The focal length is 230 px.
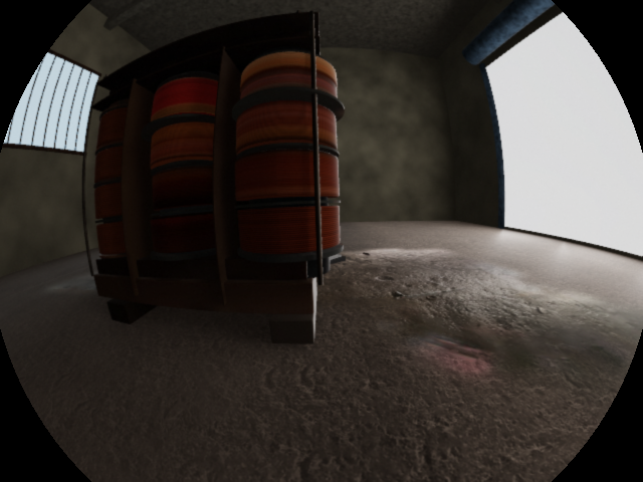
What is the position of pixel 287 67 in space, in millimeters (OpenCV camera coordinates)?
(-65, -333, 350)

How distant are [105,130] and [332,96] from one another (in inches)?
24.04

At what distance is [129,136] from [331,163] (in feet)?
1.644

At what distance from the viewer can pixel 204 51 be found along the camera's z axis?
398mm

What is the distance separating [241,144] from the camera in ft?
1.341

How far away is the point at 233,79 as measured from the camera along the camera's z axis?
0.417 metres

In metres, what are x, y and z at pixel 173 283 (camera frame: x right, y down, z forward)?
(-0.327, 0.094, 0.429)

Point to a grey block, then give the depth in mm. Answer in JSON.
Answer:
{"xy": [282, 324], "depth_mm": 413}

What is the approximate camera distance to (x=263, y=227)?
0.411m

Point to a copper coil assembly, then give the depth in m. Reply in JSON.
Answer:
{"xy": [282, 162], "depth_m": 0.382}

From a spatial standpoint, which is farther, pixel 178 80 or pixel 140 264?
pixel 140 264

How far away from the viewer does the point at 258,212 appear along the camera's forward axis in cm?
41.0

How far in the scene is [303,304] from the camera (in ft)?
1.417

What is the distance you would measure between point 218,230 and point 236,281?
109mm

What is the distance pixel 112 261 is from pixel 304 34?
76.8 centimetres

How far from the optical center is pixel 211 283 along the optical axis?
0.428m

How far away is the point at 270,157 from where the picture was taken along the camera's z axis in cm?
38.1

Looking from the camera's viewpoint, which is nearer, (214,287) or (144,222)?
(214,287)
